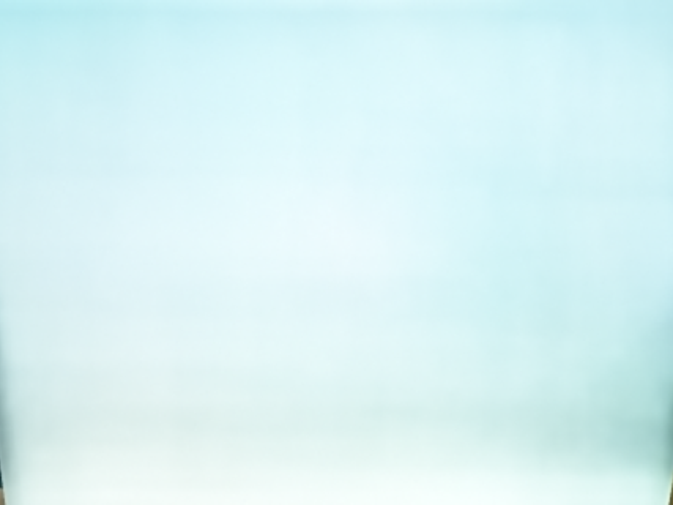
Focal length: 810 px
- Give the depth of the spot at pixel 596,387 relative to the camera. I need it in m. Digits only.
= 0.070
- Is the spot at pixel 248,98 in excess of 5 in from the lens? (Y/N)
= N
